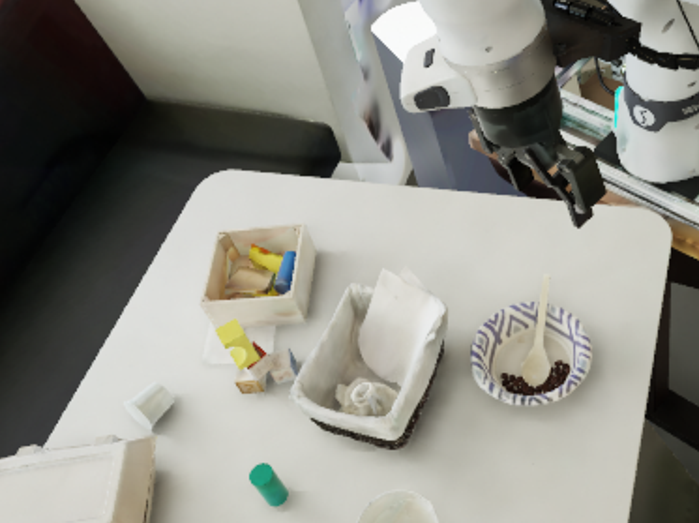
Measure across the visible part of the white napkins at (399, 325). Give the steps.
Physical size: about 14.2 cm
Edge pixels: (380, 378), (417, 278)
Apparent size = sqrt((417 - 380)^2 + (378 - 278)^2) = 107 px
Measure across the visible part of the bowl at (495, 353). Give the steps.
Physical size: about 15.1 cm
Edge pixels: (470, 353), (591, 353)
Apparent size = 591 - 470 = 121 px
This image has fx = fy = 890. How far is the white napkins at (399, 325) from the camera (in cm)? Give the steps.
Distance = focal length * physical size / apparent size = 890 * 14.2 / 107 = 118.1 cm
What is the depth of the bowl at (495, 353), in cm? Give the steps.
Distance = focal length * physical size / apparent size = 890 * 15.1 / 121 = 111.1 cm
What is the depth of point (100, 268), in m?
1.716
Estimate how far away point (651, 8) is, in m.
1.094
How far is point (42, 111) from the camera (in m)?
1.768
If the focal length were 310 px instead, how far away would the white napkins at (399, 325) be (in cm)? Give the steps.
Distance = focal length * physical size / apparent size = 310 * 14.2 / 107 = 41.1 cm
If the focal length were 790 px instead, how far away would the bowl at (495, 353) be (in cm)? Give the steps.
Distance = focal length * physical size / apparent size = 790 * 15.1 / 121 = 98.6 cm
